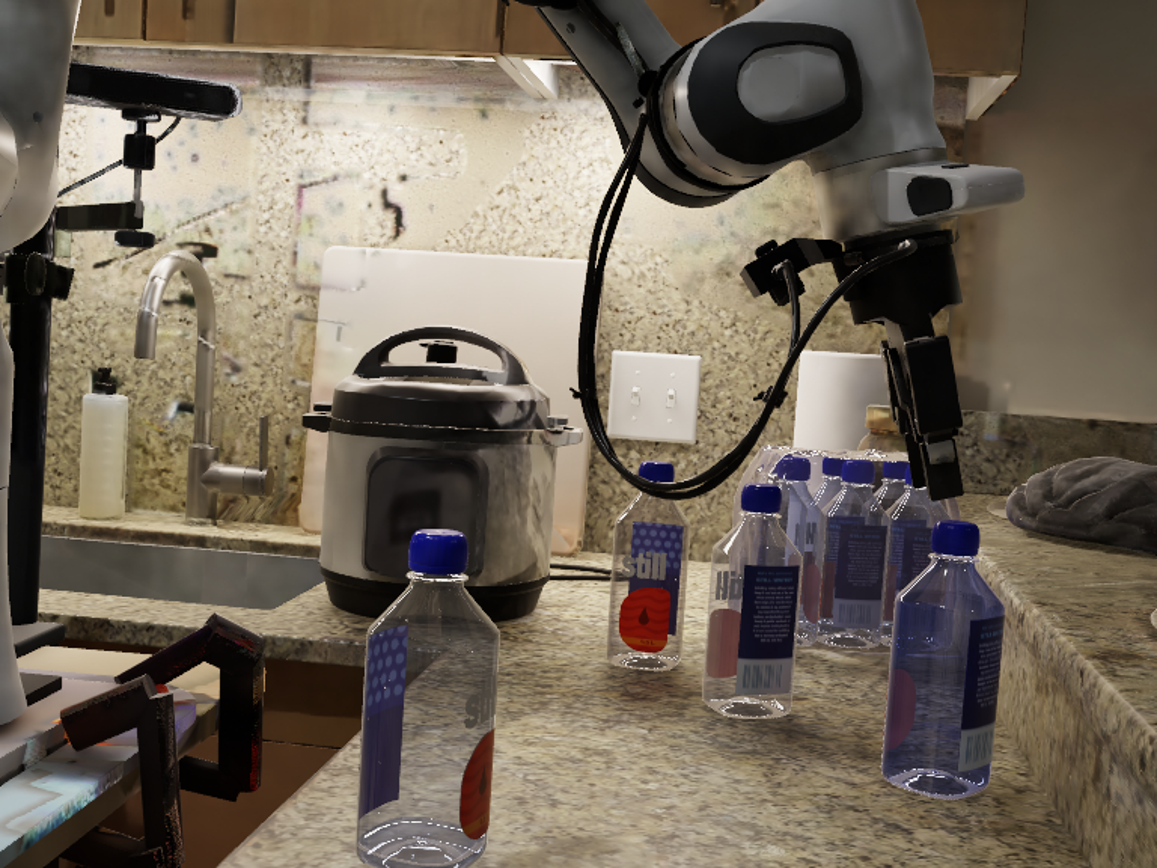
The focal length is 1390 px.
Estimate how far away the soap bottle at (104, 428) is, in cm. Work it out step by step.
Physical span ~ 20.2 cm
Endpoints: (101, 521), (106, 367)
Span in the image = sqrt((106 - 101)**2 + (521 - 367)**2) = 154 px
Depth = focal length * physical span / span in the image = 1390 * 20.2 / 154 = 182.3 cm
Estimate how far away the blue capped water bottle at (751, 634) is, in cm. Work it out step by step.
Physical span ~ 15.9 cm
Endpoints: (745, 718), (760, 512)
Span in the image = sqrt((760 - 745)**2 + (718 - 512)**2) = 207 px
Depth = focal length * physical span / span in the image = 1390 * 15.9 / 207 = 106.8 cm
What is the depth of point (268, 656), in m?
1.256
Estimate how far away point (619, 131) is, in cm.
97.8
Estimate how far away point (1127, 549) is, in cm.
129.2
